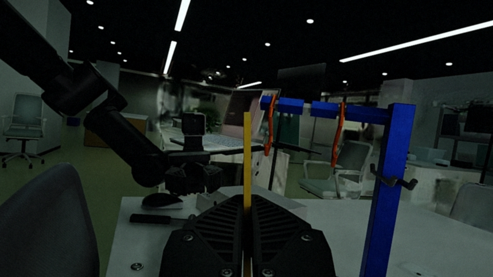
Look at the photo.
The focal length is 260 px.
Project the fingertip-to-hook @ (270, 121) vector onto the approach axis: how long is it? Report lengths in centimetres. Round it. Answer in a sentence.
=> Measured along the approach axis, the fingertips are short of the hook @ (270, 121) by 26 cm.
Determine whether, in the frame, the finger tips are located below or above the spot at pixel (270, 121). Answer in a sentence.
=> The finger tips appear below the spot at pixel (270, 121) in the frame.
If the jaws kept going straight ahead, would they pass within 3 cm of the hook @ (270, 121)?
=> no
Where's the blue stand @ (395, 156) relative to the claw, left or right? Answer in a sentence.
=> To grasp the blue stand @ (395, 156), the jaws have to slide right.
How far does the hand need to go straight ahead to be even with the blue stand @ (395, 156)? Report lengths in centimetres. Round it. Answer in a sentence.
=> Looking down the gripper's axis, the fingertips are behind the blue stand @ (395, 156) by 21 cm.
